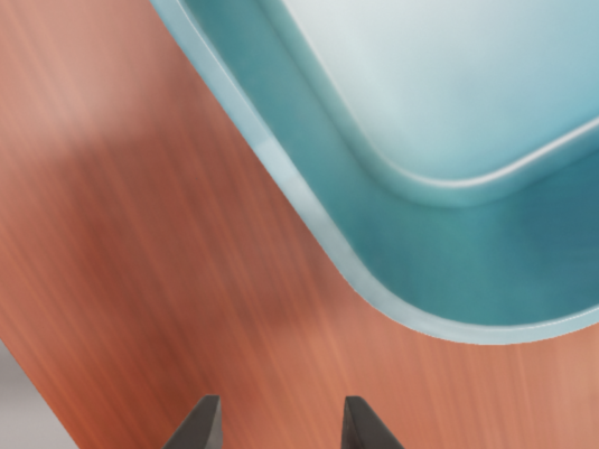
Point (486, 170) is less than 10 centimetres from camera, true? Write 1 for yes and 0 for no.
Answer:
0
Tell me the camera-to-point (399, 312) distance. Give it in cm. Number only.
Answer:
14.9
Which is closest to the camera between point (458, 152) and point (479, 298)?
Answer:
point (479, 298)
